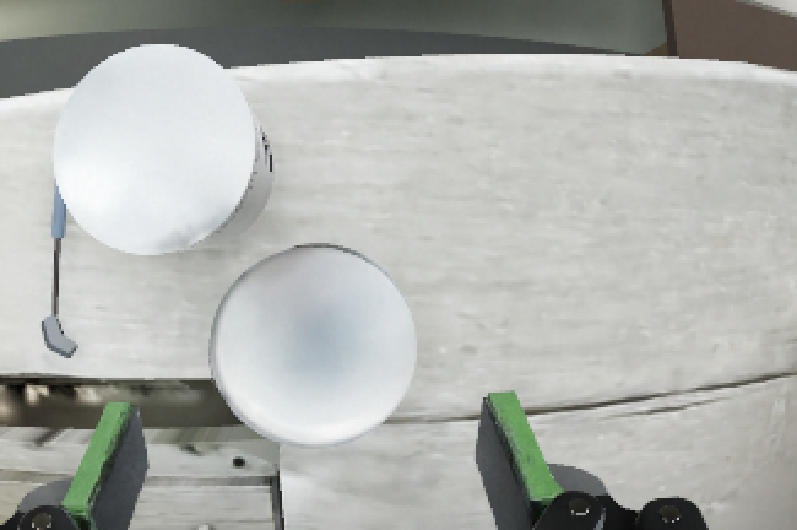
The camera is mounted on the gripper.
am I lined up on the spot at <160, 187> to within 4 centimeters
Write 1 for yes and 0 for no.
0
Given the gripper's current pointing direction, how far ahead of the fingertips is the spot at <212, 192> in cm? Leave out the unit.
4.1
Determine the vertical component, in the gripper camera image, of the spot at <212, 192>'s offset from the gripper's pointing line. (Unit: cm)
up by 4.8
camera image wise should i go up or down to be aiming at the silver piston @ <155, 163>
up
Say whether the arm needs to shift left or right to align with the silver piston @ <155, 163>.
left
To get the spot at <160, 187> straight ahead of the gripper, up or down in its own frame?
up
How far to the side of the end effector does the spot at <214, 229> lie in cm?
left by 3.0
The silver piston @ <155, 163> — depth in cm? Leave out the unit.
17.3
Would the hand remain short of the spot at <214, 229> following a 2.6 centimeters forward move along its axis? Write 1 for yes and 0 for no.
1
